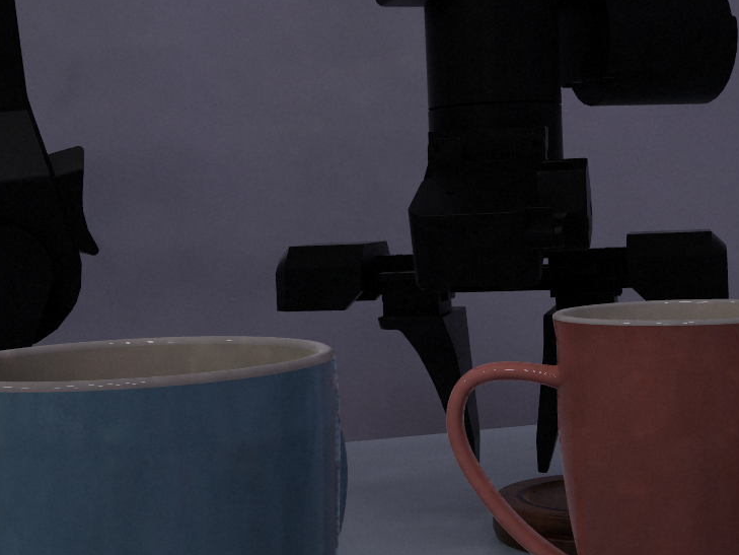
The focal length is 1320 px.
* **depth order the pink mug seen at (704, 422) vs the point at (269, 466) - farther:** The pink mug seen at (704, 422).
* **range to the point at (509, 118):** 21.2 inches.
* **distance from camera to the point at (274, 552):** 9.5 inches.
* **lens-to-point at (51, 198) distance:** 19.0 inches.
